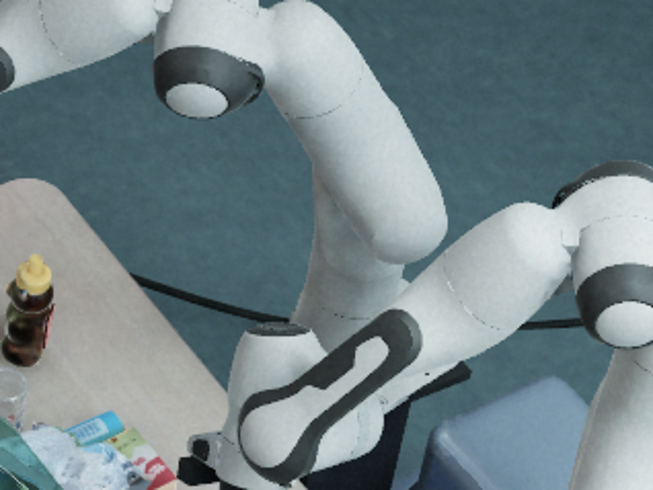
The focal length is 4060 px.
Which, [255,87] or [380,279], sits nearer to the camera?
[255,87]

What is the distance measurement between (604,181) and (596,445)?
1.025 feet

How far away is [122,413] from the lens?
189.44 inches

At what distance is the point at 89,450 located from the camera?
15.155 ft

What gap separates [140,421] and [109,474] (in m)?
0.207

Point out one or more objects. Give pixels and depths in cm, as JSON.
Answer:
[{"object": "honey bottle", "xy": [35, 335], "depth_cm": 480.3}]

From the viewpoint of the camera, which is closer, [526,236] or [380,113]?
[526,236]

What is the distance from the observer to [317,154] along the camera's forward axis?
14.964ft

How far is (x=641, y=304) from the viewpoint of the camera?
13.393 ft

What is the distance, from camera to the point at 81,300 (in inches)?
194.16

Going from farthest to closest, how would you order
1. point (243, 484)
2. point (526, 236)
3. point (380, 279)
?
1. point (380, 279)
2. point (243, 484)
3. point (526, 236)

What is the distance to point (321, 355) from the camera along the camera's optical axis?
435.6 centimetres

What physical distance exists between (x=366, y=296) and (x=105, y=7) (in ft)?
1.826

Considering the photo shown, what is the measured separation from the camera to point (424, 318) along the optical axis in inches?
164.56

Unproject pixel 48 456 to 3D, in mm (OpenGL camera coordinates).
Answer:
(-318, -241, -4629)

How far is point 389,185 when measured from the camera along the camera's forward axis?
14.990 feet

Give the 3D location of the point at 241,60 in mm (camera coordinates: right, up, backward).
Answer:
(-92, 200, -4396)

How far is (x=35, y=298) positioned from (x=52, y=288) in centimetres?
2.9
